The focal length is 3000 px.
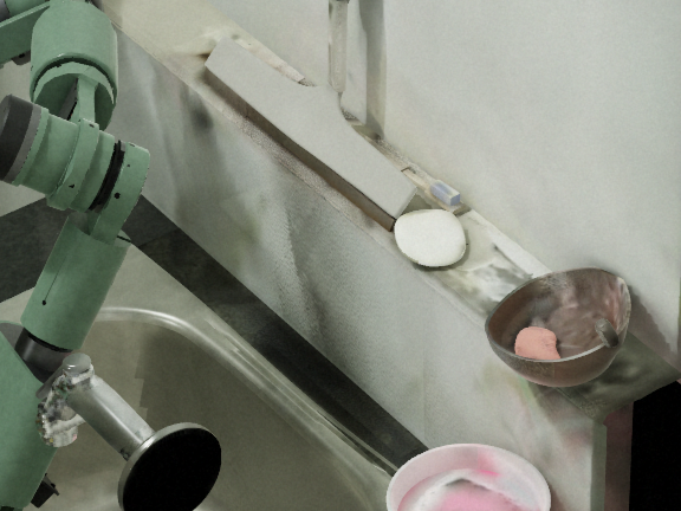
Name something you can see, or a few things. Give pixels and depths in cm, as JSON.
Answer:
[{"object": "long grey bar", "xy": [312, 124], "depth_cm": 227.7}, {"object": "brown bowl", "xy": [568, 301], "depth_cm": 211.4}, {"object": "silver sink tap", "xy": [72, 364], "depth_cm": 186.1}]

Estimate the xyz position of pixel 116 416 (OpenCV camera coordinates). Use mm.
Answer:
(-137, 99, 1836)

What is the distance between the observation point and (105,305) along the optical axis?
95.18 inches

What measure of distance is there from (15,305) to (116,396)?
58.5cm

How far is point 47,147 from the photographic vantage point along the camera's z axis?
1.975m

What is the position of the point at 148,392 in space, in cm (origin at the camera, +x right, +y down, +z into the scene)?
(-15.7, 11.2, 245.8)

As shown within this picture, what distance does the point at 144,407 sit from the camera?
2469mm

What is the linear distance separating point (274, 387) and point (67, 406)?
462 millimetres

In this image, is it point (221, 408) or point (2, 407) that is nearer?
point (2, 407)

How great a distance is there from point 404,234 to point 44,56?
29.6 cm

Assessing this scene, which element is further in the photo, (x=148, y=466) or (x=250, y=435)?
(x=250, y=435)

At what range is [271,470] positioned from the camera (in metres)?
2.373

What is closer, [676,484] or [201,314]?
[676,484]

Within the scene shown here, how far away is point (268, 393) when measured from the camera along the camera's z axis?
233.0 cm

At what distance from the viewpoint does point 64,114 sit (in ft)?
6.752

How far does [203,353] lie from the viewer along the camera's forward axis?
93.92 inches

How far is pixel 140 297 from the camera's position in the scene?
7.955ft

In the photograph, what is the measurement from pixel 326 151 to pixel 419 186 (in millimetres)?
75
